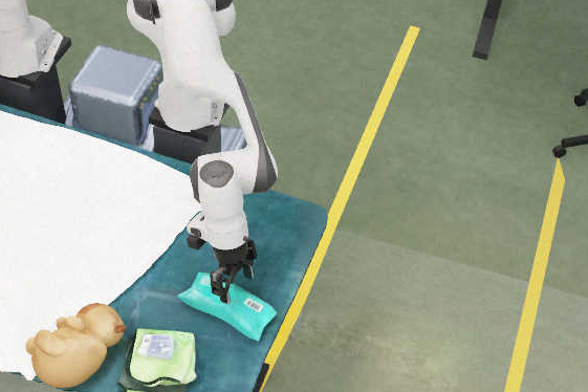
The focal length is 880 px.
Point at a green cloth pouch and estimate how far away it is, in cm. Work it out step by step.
Pixel: (144, 377)
Opposite edges: (121, 371), (195, 376)
Size in the image = sqrt((195 - 121)^2 + (376 - 371)^2) = 74 px
Physical size: about 16.5 cm
Depth = focal length * physical size / size in the image = 880 * 16.5 / 74 = 196.2 cm
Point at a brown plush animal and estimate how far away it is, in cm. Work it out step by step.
Pixel: (68, 368)
Opposite edges: (35, 374), (119, 316)
Size in the image = sqrt((119 - 35)^2 + (374 - 316)^2) = 102 px
Physical size: about 20.9 cm
Depth = focal length * physical size / size in the image = 880 * 20.9 / 102 = 180.3 cm
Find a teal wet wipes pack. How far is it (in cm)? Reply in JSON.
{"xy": [251, 307], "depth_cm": 204.4}
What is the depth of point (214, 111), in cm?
242.8
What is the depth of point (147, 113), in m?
2.525
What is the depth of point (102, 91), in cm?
243.2
